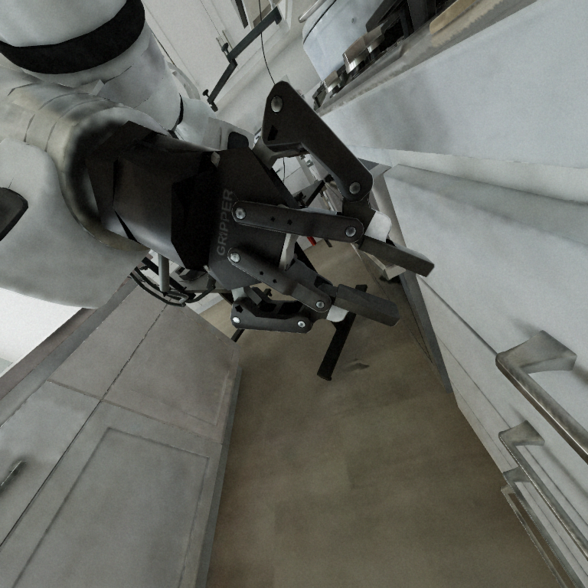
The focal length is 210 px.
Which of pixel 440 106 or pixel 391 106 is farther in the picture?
pixel 391 106

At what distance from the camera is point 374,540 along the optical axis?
2.045ft

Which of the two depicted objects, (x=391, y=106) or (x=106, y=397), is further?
(x=106, y=397)

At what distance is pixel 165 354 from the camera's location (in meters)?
0.968

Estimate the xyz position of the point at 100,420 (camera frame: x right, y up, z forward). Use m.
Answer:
(-0.630, -0.413, 0.669)

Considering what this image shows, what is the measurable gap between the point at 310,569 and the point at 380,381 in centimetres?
64.7

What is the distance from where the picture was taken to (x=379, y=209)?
288 millimetres

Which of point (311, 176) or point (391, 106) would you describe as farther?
point (311, 176)

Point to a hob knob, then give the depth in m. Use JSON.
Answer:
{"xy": [355, 60], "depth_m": 0.365}

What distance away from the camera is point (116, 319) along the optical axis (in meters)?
0.849

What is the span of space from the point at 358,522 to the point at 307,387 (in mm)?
519

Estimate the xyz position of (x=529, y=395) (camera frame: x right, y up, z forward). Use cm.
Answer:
(12.9, -5.5, 11.2)

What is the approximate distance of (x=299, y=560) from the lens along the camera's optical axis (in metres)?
0.684

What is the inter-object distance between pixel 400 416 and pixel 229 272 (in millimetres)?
936

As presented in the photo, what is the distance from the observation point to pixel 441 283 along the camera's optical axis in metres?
0.240

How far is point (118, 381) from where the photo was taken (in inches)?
29.79

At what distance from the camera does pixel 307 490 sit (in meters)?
0.799

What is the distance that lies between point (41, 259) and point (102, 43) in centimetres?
14.3
